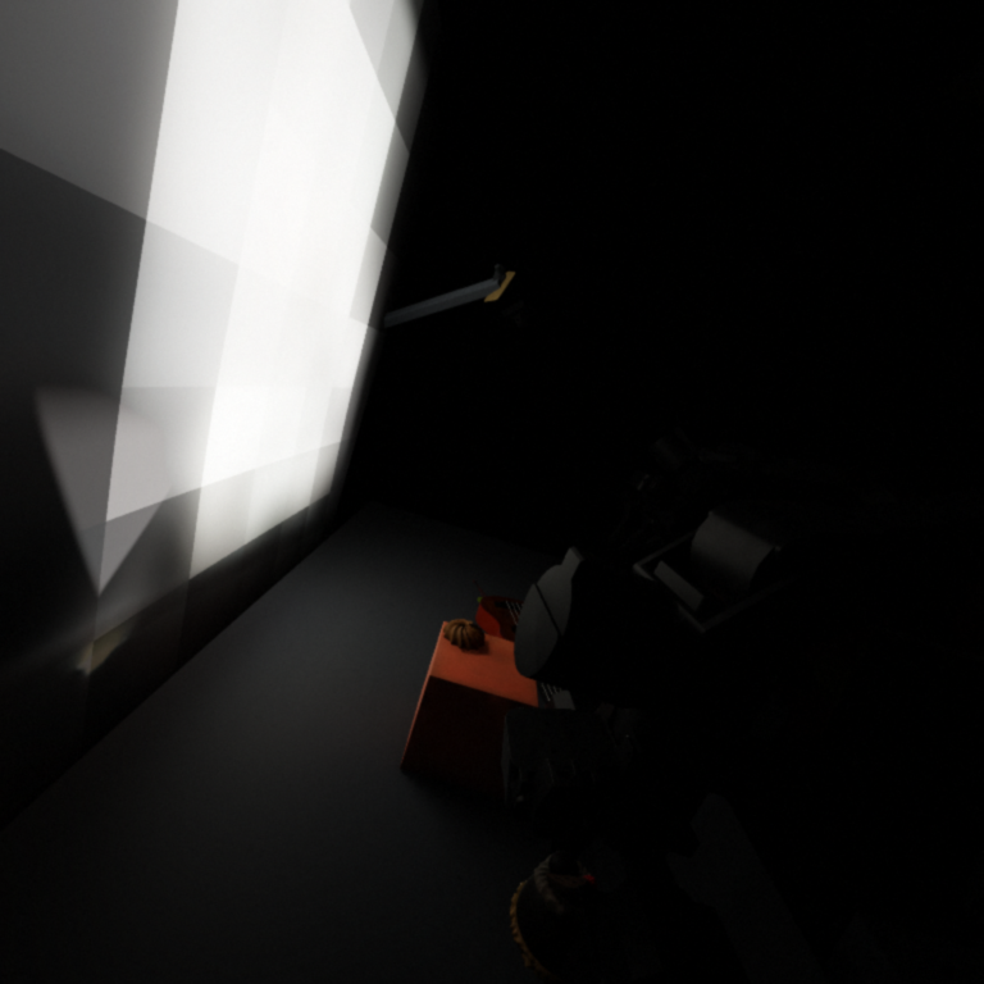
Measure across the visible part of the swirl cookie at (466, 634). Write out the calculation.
Physical size: about 4.4 cm
Endpoints: (443, 631), (485, 638)
Size in the image = sqrt((485 - 443)^2 + (638 - 631)^2) = 43 px
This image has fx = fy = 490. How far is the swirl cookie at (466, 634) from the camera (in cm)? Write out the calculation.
Depth = focal length * physical size / size in the image = 490 * 4.4 / 43 = 50.1 cm
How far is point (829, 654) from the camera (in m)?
1.362
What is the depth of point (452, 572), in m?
0.918
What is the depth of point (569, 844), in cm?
32.4
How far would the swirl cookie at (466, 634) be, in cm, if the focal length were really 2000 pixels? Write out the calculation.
Depth = focal length * physical size / size in the image = 2000 * 4.4 / 43 = 204.7 cm
